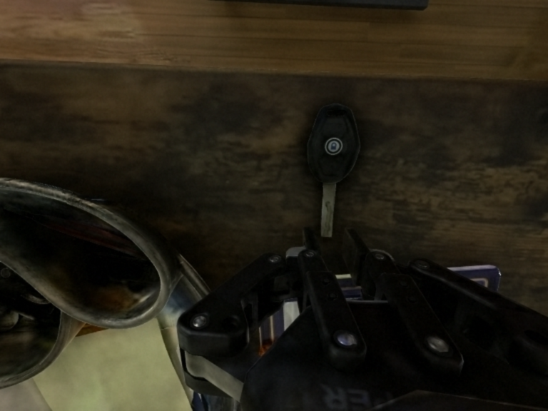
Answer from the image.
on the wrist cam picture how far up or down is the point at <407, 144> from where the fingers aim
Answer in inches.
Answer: 2.5 in up
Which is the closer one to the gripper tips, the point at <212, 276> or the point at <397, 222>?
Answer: the point at <397, 222>
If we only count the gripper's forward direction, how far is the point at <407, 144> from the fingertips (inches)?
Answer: 0.7 in
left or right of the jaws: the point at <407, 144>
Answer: right
